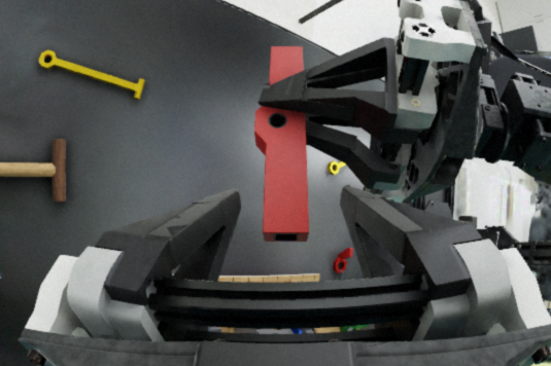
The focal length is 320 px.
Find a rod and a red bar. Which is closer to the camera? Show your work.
Rod: at (85, 71), depth: about 29.8 cm
Red bar: at (283, 214), depth: about 15.5 cm
Depths: 15.5 < 29.8
Closer to the camera: red bar
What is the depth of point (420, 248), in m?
0.081
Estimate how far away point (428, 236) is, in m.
0.085
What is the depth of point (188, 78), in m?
0.382
